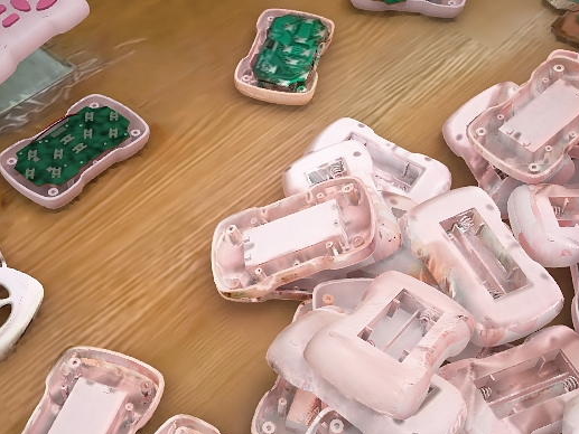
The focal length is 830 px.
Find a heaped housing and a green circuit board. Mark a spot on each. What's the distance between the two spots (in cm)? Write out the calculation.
Heaped housing: at (450, 243), depth ≈ 42.6 cm
Green circuit board: at (65, 152), depth ≈ 49.6 cm
Gap in the image plane ≈ 22.1 cm
Depth gap = 49.6 - 42.6 = 7.0 cm
Straight-line distance = √(gap in the image plane² + depth gap²) = √(22.1² + 7.0²) = 23.2 cm
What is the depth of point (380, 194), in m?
0.464
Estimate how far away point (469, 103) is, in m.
0.519
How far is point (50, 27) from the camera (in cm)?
46.1
